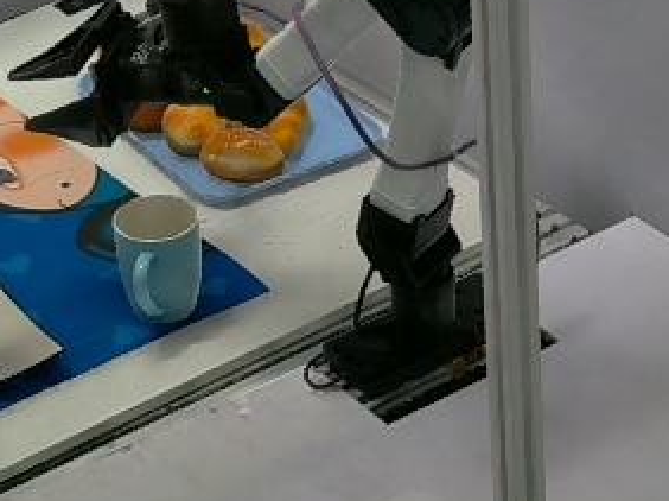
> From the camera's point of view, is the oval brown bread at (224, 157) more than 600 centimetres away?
no
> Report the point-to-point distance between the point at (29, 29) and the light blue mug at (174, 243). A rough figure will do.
64 centimetres
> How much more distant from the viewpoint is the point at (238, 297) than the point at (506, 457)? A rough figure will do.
83 centimetres
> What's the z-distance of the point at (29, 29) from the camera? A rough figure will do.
422 centimetres
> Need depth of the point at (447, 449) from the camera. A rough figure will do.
351 centimetres
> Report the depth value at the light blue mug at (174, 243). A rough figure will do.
366 centimetres
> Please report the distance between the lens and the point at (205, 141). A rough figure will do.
395 centimetres
